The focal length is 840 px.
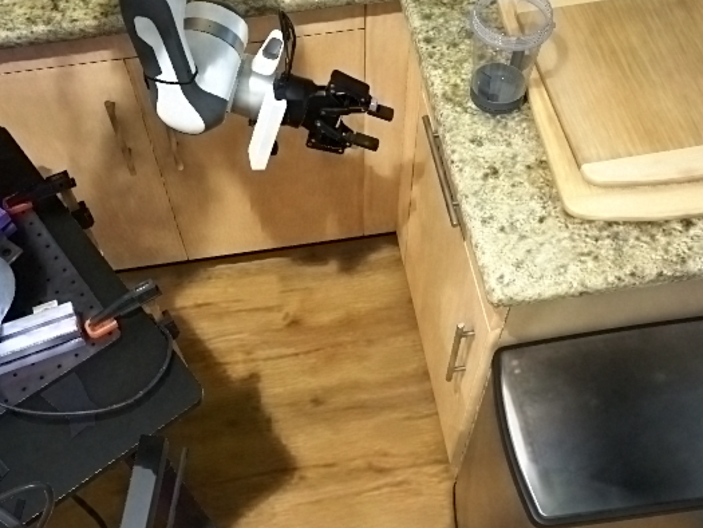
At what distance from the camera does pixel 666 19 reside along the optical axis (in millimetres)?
1215

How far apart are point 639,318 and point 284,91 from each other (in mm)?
598

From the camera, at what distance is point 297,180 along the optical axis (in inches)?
68.48

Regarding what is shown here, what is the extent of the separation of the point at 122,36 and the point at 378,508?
1.043m

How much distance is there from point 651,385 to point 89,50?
1.004 metres

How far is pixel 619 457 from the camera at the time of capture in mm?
1126

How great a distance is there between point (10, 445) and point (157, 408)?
7.33 inches

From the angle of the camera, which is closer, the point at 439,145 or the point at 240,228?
the point at 439,145

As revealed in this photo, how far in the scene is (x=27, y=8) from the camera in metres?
1.290

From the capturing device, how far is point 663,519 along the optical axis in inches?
45.42

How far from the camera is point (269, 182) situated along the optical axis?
1732mm

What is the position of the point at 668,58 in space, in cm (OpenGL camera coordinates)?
(44.1, 28.6, -117.5)

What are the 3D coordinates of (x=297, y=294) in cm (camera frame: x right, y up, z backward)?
(-12.8, -7.1, -199.9)

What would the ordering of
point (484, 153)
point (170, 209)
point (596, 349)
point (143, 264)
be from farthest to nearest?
point (143, 264) → point (170, 209) → point (596, 349) → point (484, 153)

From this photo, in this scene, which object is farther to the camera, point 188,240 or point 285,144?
point 188,240

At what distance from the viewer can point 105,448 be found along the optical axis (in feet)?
3.423

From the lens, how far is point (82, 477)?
1.024 m
